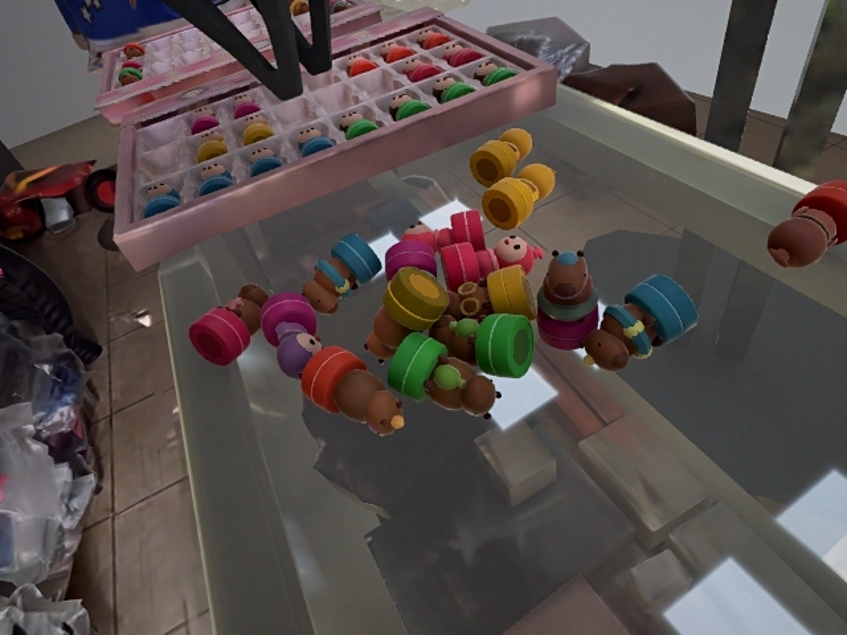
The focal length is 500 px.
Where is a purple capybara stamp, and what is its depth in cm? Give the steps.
Pixel: (564, 312)
Edge pixels: (537, 295), (597, 295)
Apparent size = 597 - 537 = 60 px
Actual size: about 2.1 cm
Depth = focal length * actual size / apparent size = 500 * 2.1 / 60 = 17.5 cm
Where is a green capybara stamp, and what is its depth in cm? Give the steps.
Pixel: (477, 394)
Edge pixels: (410, 362), (492, 406)
Apparent size = sqrt((492 - 410)^2 + (406 - 362)^2) = 93 px
Actual size: about 3.1 cm
Depth = focal length * actual size / apparent size = 500 * 3.1 / 93 = 16.7 cm
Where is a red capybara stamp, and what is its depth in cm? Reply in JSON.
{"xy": [244, 320], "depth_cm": 21.6}
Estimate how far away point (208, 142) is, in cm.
33.2
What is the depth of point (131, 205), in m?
0.296
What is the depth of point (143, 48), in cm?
59.6
